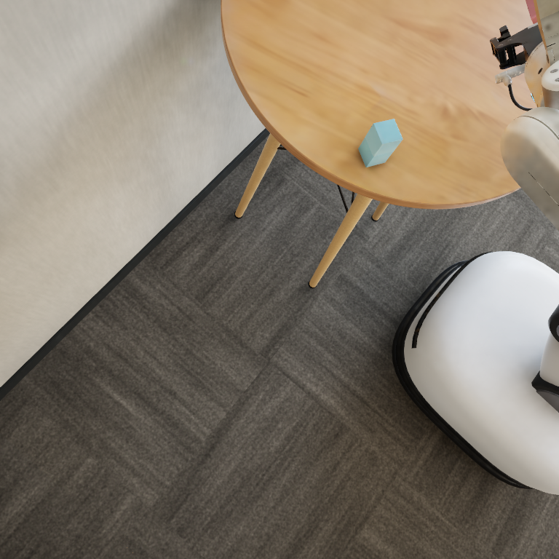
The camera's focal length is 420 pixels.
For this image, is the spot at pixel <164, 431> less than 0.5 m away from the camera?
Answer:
No.
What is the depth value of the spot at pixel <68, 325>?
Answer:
1.152 m.
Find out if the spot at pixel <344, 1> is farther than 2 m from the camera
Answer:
No.
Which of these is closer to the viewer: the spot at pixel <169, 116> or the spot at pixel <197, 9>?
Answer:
The spot at pixel <197, 9>.
